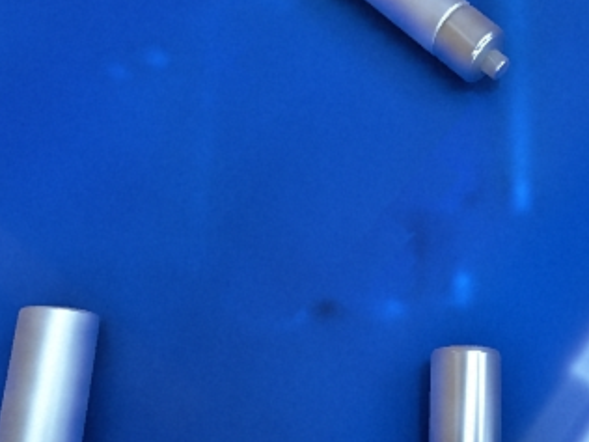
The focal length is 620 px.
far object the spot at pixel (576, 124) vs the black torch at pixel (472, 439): The spot at pixel (576, 124)
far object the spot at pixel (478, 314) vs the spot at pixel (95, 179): The spot at pixel (95, 179)
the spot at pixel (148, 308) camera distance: 13.0 cm
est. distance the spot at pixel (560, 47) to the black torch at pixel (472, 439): 8.7 cm
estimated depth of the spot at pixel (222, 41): 15.0 cm
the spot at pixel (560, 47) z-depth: 13.0 cm
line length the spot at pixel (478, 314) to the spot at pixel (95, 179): 8.3 cm
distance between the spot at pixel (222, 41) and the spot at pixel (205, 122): 2.0 cm
